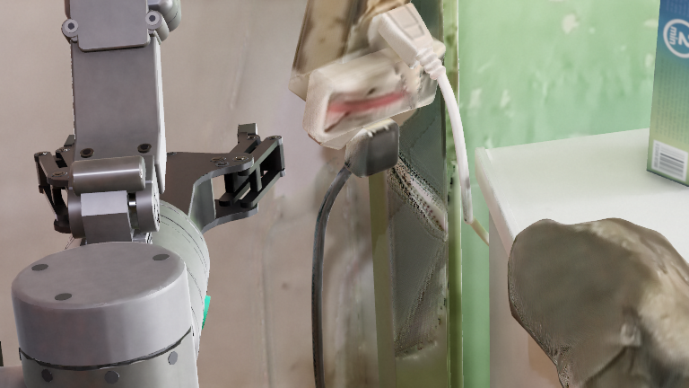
Prompt: Which one is more in the foreground, the grey power cord at (384,151) or the spot at pixel (283,280)?
Response: grey power cord at (384,151)

Prompt: Taking 420 mm as the threshold, is the white power plug at (418,42) beyond it from the camera? True or false?
Response: true

Prompt: camera to the spot at pixel (259,344) distance pls
Report lengths in millimeters.
Response: 1302

Prompt: Does the spot at pixel (116,345) or the spot at pixel (387,105) sit farther from the camera?
Response: spot at pixel (387,105)

Prompt: What depth does the camera see the spot at pixel (322,170) at, in millimeters?
Response: 1229

Prompt: How far back from the lens is the spot at pixel (471,210), in millimeters?
Response: 1121

